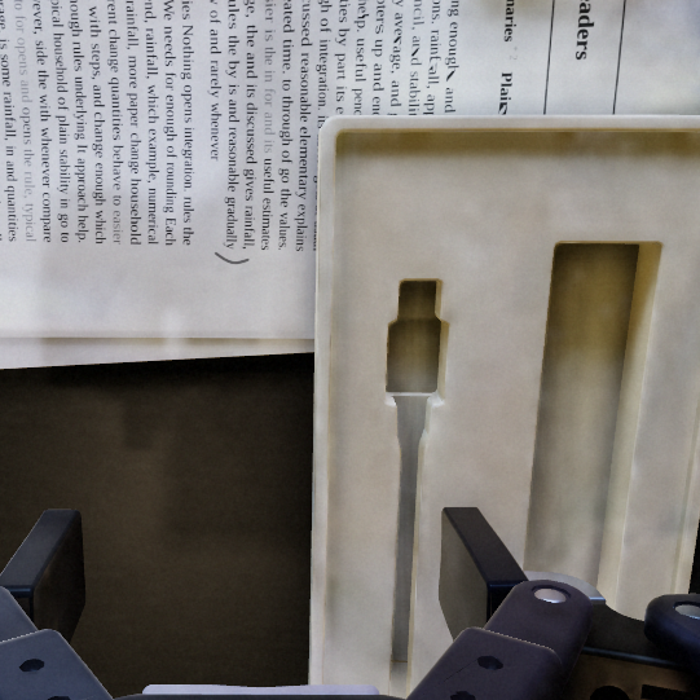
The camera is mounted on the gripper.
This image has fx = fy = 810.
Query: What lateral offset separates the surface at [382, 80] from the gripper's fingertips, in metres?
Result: For the surface at [382, 80]: 0.028 m to the right.
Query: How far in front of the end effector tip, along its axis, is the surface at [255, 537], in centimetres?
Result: Approx. 3.8 cm.
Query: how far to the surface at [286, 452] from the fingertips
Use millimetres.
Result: Roughly 38 mm.
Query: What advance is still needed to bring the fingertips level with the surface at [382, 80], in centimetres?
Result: It's 3.1 cm.
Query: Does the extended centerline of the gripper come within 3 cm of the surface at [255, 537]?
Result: yes
